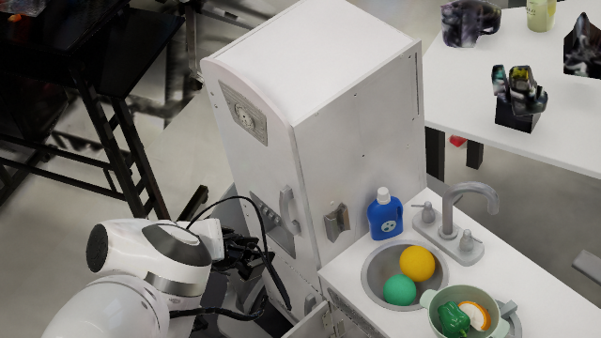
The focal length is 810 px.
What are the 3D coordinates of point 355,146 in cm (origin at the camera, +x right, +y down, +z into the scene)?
(9.7, -3.9, 142.1)

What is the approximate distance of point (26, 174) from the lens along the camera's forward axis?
302.0 centimetres

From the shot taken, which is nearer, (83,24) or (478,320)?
(478,320)

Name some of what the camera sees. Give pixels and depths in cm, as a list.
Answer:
- yellow ball (417, 257): 151.3 cm
- tap spout (446, 222): 151.2 cm
- tap knob (428, 218): 155.8 cm
- blue detergent bottle (392, 214): 152.8 cm

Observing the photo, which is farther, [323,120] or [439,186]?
[439,186]

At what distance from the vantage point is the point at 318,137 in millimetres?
1338

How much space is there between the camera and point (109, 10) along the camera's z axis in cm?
212.8

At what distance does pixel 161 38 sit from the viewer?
2.288 meters

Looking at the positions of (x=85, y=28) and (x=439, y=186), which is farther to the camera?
(x=85, y=28)

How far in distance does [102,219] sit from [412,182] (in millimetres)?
1613

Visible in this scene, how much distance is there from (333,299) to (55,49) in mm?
1005

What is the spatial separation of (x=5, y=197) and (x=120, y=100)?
38.12 inches

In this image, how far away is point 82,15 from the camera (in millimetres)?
2127

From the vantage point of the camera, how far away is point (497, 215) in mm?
2689

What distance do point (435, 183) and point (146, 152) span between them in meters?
1.493

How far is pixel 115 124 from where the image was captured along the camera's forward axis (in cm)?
228.7

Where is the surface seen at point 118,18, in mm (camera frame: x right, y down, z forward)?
(-534, -443, 2366)

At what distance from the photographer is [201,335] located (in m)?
2.182
